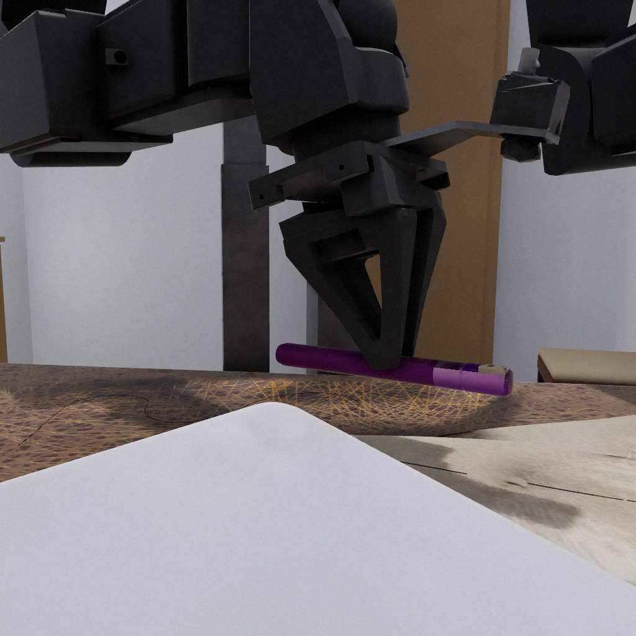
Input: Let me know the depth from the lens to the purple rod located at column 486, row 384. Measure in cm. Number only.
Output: 27.9
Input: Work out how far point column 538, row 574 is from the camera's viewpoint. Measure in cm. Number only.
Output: 15.7
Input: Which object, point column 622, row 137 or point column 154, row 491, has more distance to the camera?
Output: point column 622, row 137
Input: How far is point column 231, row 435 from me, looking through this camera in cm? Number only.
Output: 19.9
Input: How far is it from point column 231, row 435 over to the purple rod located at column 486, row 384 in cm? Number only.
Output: 13.3
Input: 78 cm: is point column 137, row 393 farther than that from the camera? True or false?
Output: False.
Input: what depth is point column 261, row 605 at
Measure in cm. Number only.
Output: 13.0
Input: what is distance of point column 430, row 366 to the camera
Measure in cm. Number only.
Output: 29.6
